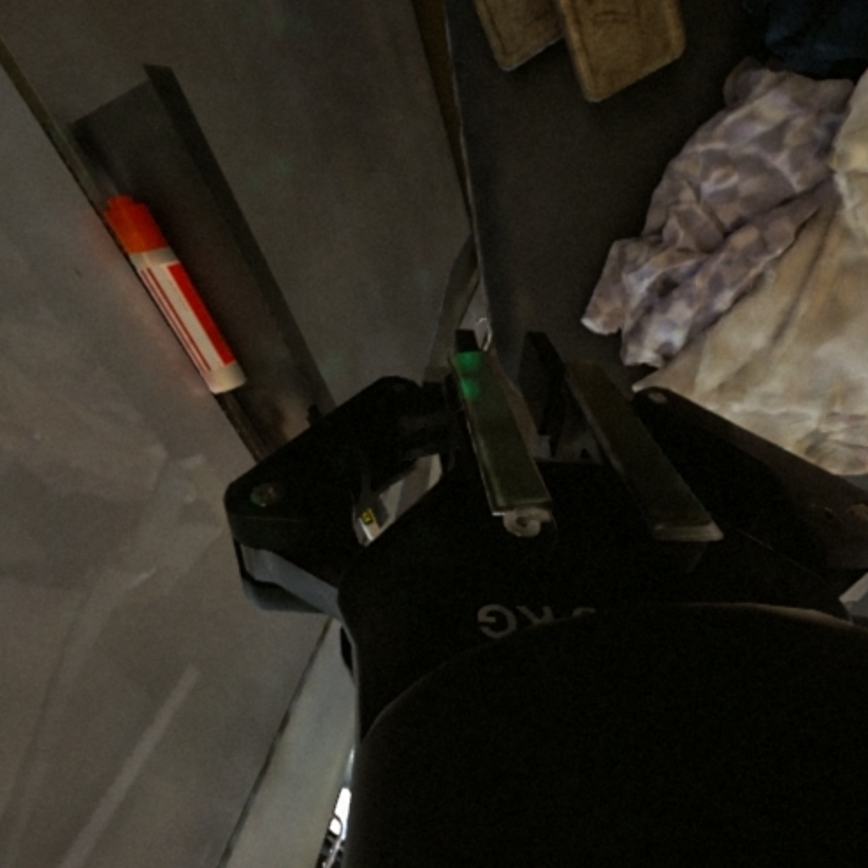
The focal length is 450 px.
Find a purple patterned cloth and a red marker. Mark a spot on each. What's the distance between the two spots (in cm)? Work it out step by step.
Purple patterned cloth: pixel (723, 239), depth ≈ 30.0 cm
Red marker: pixel (180, 301), depth ≈ 27.5 cm
Difference across the image ≈ 35.3 cm
Depth difference = 30.0 - 27.5 = 2.5 cm
Straight-line distance = √(difference across the image² + depth difference²) = √(35.3² + 2.5²) = 35.4 cm
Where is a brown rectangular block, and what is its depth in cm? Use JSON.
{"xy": [517, 18], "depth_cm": 25.9}
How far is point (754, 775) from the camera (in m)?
0.03
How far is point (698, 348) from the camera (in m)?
0.34
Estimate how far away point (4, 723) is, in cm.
18.9
